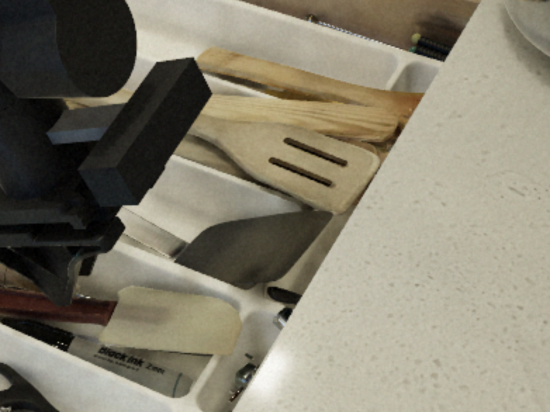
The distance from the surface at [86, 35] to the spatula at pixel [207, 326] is 0.24 metres.
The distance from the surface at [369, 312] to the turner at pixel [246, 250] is 0.19 metres.
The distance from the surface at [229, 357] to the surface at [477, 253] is 0.18 metres.
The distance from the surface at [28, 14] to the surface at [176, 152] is 0.32 metres.
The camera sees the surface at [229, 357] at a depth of 0.71 metres.
